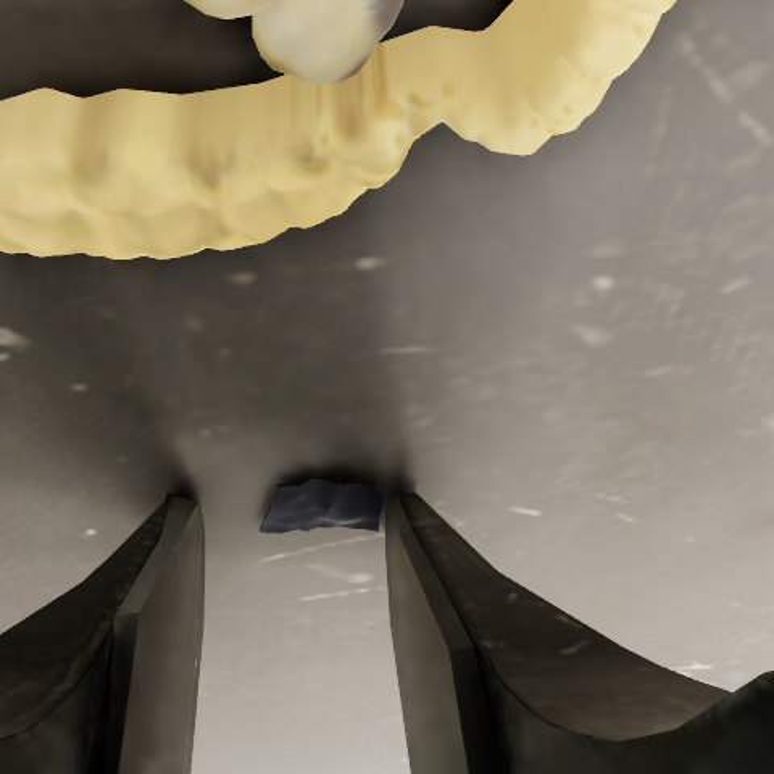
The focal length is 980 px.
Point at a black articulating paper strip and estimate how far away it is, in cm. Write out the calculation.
Pixel: (310, 508)
Edge pixels: (271, 505), (383, 504)
Size in pixels = sqrt((383 - 271)^2 + (505 - 504)^2) = 112 px
Actual size ≈ 1.7 cm
Depth = focal length * actual size / size in pixels = 980 * 1.7 / 112 = 14.9 cm
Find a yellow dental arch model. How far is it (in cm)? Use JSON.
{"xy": [21, 186], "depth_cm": 8.7}
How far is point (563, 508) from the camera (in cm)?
14.6
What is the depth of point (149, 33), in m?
0.088
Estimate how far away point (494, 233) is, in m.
0.105
